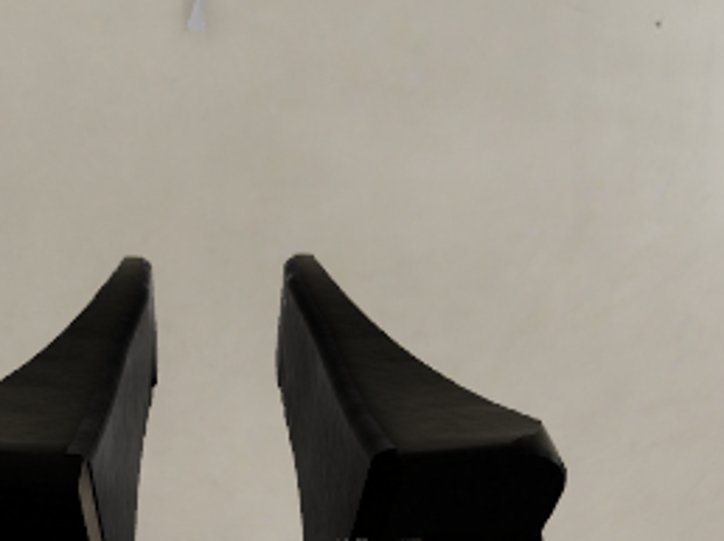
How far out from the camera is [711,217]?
0.793 ft

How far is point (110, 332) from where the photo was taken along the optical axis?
0.09m

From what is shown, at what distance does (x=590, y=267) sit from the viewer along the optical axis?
0.24 meters

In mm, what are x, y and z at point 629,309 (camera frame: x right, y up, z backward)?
(106, -17, -248)

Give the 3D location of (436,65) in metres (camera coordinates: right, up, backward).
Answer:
(0.025, 0.062, -0.197)

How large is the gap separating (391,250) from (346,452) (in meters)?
0.14

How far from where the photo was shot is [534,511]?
0.242ft

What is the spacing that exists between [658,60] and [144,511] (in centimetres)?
25.4

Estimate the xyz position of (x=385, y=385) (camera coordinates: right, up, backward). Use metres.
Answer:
(0.003, -0.015, -0.085)

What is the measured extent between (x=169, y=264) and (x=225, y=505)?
0.10m

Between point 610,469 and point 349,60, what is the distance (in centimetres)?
21.2

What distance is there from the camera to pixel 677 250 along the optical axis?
243mm

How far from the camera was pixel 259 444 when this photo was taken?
0.771 feet

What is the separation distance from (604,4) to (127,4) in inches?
6.10

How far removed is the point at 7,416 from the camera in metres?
0.07

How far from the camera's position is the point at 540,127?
0.695 feet

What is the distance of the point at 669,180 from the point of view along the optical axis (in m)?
0.23

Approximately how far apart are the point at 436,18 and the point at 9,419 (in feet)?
0.56
